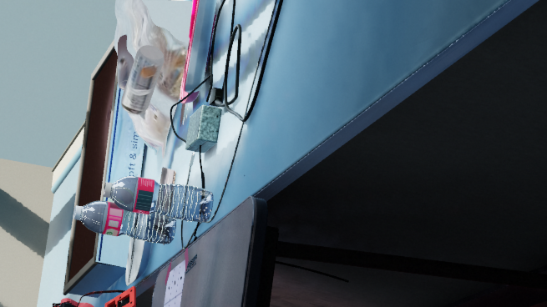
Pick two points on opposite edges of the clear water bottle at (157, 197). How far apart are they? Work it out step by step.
Actual span ≈ 18.6 cm
Edge pixels: (111, 190), (212, 207)
Apparent span = √((212 − 111)² + (207 − 190)²) = 102 px
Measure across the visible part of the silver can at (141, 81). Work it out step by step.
Actual span ≈ 14.9 cm
Edge pixels: (131, 113), (153, 46)
Apparent span = √((153 − 131)² + (113 − 46)²) = 71 px
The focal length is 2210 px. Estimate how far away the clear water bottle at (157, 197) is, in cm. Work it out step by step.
Distance = focal length × actual span ÷ apparent span = 2210 × 18.6 ÷ 102 = 403.0 cm
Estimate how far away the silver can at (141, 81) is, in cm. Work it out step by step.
Distance = focal length × actual span ÷ apparent span = 2210 × 14.9 ÷ 71 = 463.8 cm
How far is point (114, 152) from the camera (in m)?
4.914
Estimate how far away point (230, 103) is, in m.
3.972
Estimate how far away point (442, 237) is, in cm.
379.1
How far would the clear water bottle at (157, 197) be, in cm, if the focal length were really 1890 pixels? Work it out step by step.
Distance = focal length × actual span ÷ apparent span = 1890 × 18.6 ÷ 102 = 344.6 cm
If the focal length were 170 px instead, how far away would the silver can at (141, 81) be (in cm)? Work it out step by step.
Distance = focal length × actual span ÷ apparent span = 170 × 14.9 ÷ 71 = 35.7 cm
